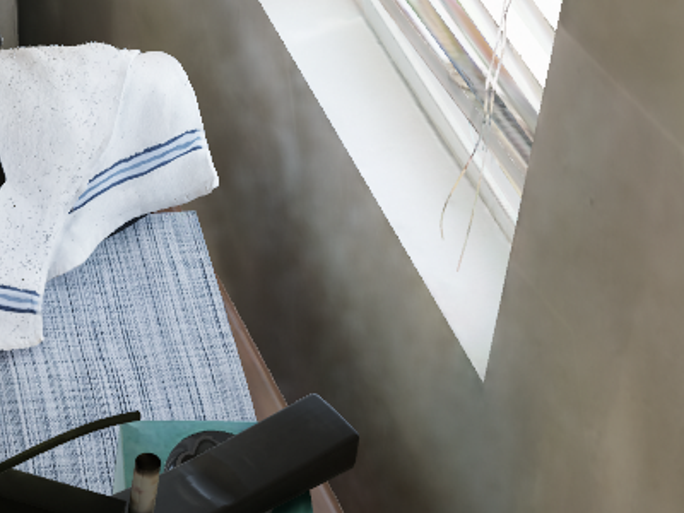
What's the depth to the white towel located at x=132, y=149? I'd say 1.94 m.
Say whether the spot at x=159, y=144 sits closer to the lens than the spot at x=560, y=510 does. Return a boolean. False
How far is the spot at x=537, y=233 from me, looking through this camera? 1.62 m, roughly.
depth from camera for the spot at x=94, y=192 1.94 m from the camera.
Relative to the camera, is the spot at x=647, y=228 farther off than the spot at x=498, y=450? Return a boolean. False
